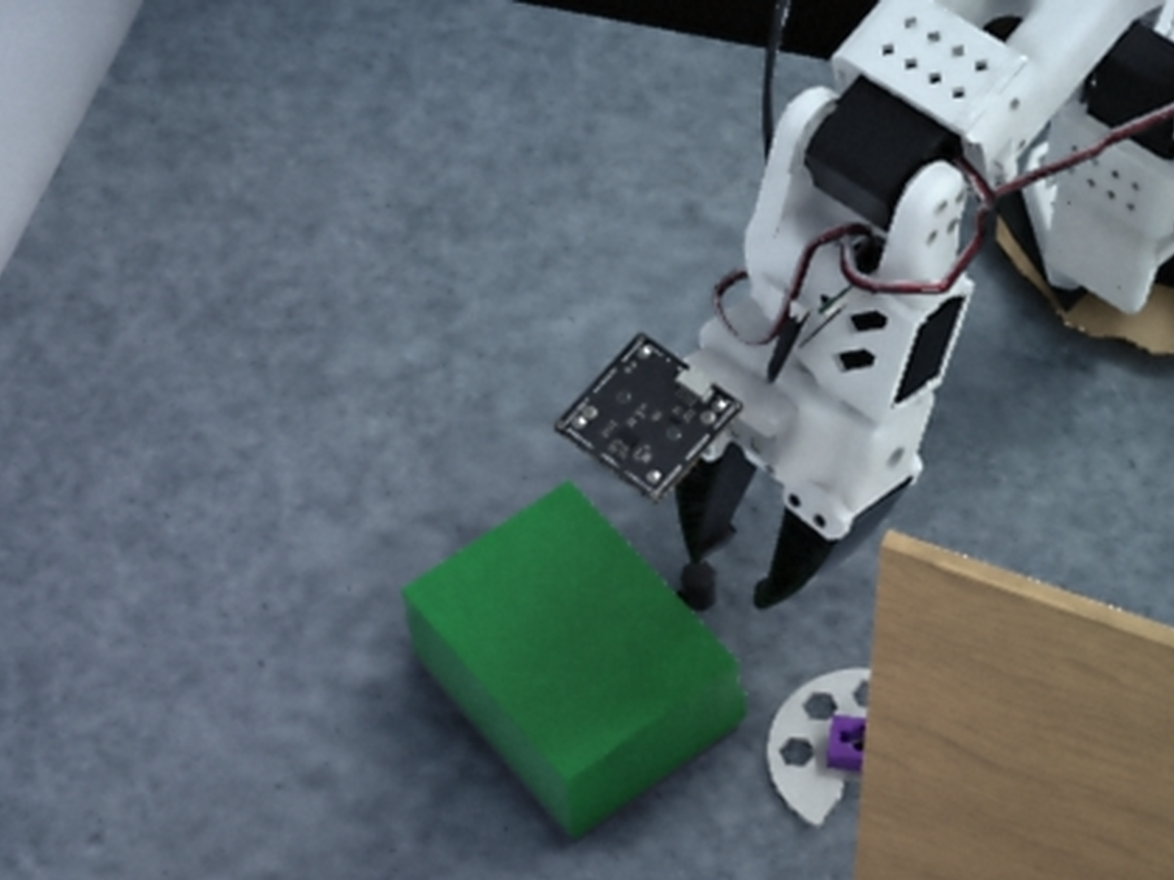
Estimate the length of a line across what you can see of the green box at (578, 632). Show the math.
Actual span ≈ 10.3 cm
Endpoints: (501, 521), (677, 773)
Span in the image = sqrt((677 - 501)^2 + (773 - 521)^2) = 307 px
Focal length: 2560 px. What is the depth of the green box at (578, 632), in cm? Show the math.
Distance from the camera = focal length * actual span / span in the image = 2560 * 10.3 / 307 = 85.9 cm
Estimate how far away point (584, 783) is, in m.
0.817
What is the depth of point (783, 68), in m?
1.016
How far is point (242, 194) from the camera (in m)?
0.995
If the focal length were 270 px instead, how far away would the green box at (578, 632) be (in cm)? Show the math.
Distance from the camera = focal length * actual span / span in the image = 270 * 10.3 / 307 = 9.1 cm
